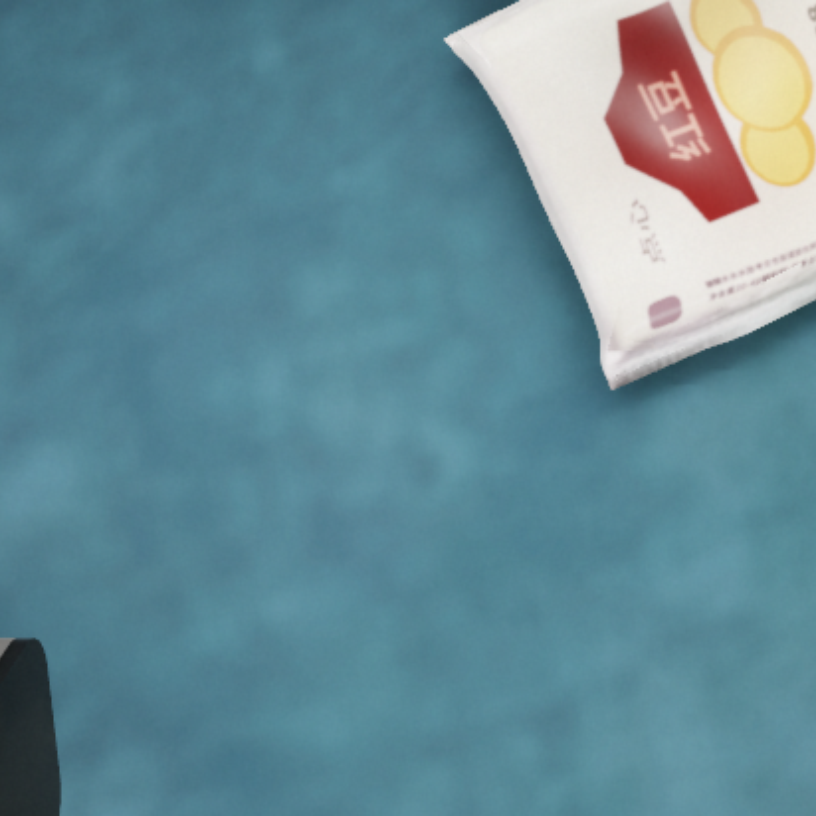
Do I correct left or right to get aligned with the white snack packet at pixel (735, 109)?

right

Tell me how to nudge the arm so it's aiming right at the spot at (731, 248). Use meters.

0.057 to the right / 0.007 up

What would it take, sideways and vertically, for the arm to point at the spot at (747, 195) (meters)?

0.061 to the right / 0.019 up

Where's the spot at (789, 92) relative to the claw, left or right?

right

In the approach direction, what's the distance between the fingertips and the spot at (789, 92) (meters)? Leave out the unit.

0.206

How far from the camera would you say the white snack packet at pixel (735, 109) is (meters)? Leave out the unit.

0.325

